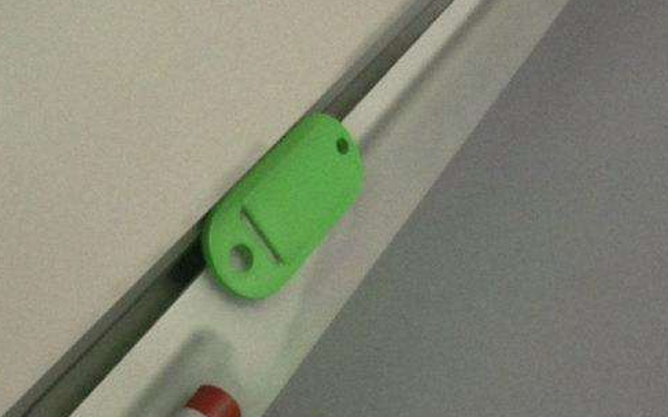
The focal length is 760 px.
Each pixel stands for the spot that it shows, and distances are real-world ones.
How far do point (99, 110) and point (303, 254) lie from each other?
0.055m

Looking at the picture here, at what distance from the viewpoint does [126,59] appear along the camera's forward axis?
12.0 cm

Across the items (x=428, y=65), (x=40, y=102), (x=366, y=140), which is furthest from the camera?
(x=428, y=65)

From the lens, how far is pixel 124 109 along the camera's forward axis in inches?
4.63

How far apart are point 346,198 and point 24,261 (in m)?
0.078

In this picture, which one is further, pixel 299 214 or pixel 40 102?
pixel 299 214

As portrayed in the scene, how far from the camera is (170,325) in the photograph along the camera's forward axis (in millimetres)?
134

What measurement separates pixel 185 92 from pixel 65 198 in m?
0.029

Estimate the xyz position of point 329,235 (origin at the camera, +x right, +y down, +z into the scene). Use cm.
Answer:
(-0.1, 0.6, 16.5)

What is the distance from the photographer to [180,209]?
0.122 meters

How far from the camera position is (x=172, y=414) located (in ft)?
0.429

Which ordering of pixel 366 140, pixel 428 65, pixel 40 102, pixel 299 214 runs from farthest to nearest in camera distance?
pixel 428 65
pixel 366 140
pixel 299 214
pixel 40 102

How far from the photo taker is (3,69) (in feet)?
0.346

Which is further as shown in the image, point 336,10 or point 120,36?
point 336,10

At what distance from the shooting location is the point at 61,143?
10.9cm

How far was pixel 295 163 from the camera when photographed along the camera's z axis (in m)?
0.156

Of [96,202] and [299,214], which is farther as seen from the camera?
[299,214]

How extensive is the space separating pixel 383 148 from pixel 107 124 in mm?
82

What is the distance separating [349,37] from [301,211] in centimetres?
3.7

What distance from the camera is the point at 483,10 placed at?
0.224 m

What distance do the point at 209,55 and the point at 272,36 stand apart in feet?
0.052

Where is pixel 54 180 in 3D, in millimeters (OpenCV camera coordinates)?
(-40, -4, 108)

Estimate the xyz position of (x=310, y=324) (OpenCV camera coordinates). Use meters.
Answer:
(-0.005, 0.024, 0.157)
